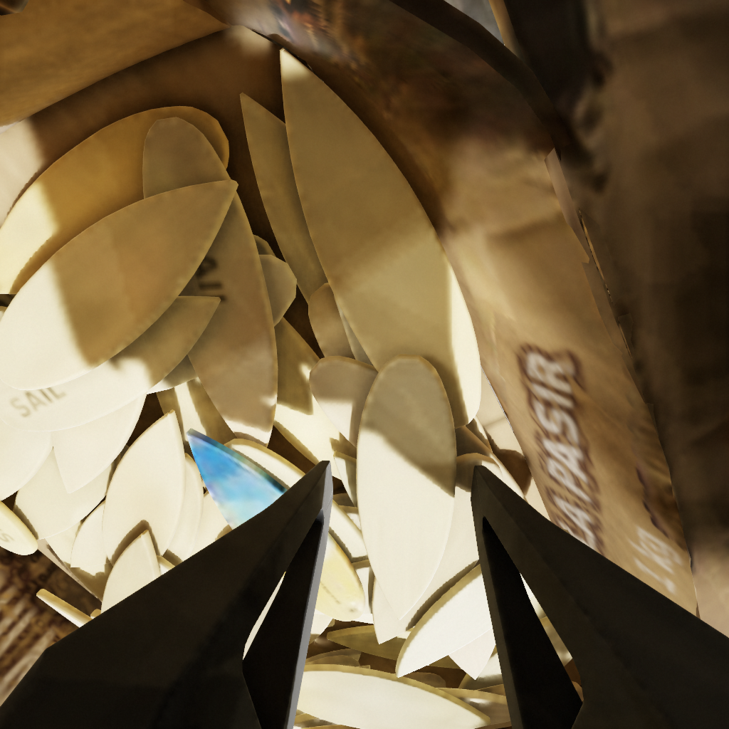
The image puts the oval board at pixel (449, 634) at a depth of 143 millimetres.
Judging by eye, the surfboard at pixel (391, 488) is 115 millimetres from the camera.
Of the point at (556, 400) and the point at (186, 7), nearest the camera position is the point at (186, 7).
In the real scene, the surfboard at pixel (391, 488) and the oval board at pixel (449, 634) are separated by 79 millimetres, point to point.
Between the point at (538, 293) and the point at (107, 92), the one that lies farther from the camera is the point at (107, 92).
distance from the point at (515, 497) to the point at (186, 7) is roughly 128 millimetres
